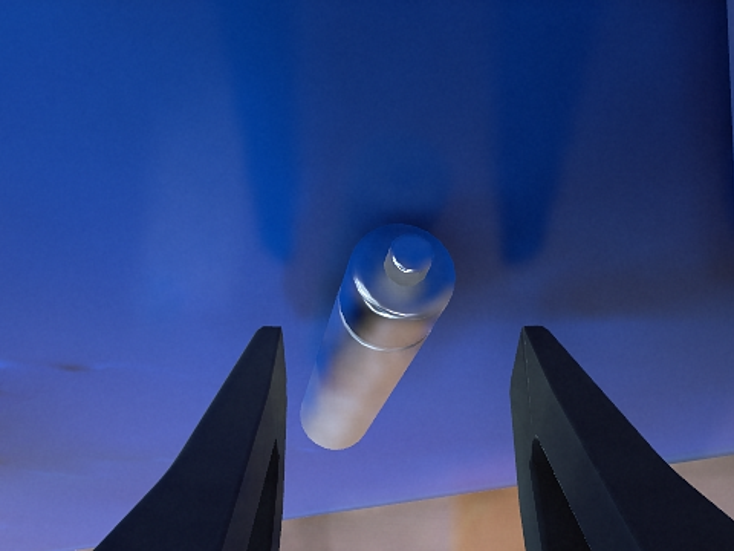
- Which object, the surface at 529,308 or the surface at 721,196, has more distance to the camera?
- The surface at 529,308 is more distant.
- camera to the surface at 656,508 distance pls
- 7.4 cm.
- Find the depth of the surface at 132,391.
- 15.5 cm.
